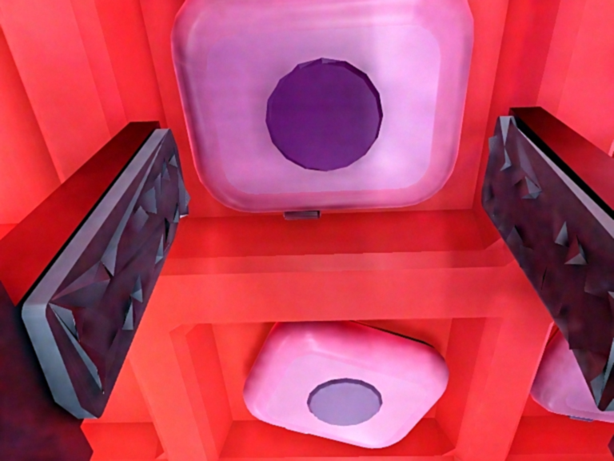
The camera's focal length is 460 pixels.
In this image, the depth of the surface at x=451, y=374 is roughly 11.7 centimeters.
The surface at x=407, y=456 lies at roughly 12.7 centimeters from the camera.
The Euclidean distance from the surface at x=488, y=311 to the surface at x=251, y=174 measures 5.5 centimeters.
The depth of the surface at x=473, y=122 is 8.4 centimeters.
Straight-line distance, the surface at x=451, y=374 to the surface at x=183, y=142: 8.6 centimeters.
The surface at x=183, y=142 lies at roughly 8.7 centimeters from the camera.
